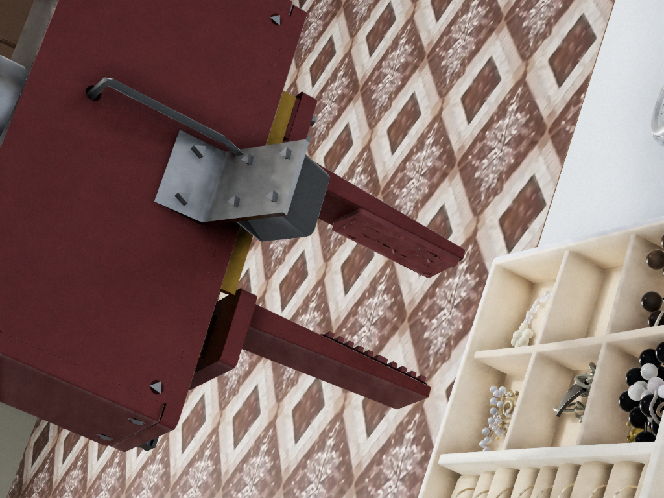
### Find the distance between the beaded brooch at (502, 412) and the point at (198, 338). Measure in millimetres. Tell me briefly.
Around 165 millimeters.

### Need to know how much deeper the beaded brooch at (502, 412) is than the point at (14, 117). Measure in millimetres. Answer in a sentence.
My estimate is 130 millimeters.

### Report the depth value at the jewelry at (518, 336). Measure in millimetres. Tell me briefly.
Looks like 679 millimeters.

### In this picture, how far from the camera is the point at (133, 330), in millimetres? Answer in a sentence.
I'd say 534 millimeters.

